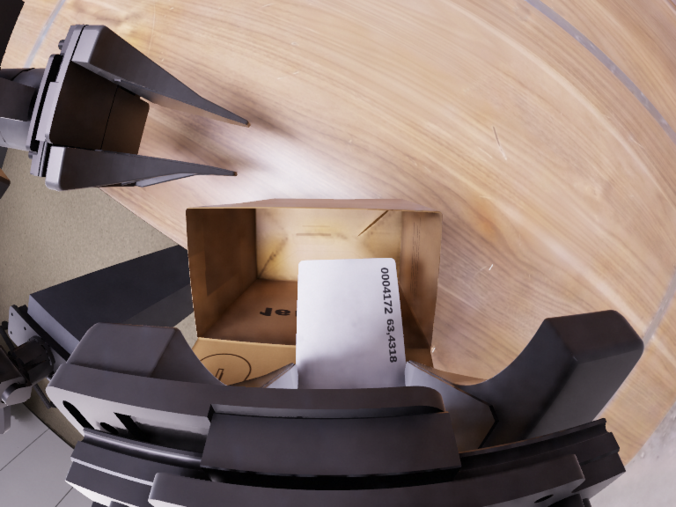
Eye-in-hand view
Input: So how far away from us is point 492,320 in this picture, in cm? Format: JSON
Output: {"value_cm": 35.2}
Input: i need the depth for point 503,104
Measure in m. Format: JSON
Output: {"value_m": 0.312}
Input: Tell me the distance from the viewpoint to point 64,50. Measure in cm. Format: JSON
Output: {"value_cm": 10.9}
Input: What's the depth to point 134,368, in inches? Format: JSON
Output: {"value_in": 1.6}
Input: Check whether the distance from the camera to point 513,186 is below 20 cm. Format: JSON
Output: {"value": false}
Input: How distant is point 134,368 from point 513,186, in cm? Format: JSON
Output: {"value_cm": 36.9}
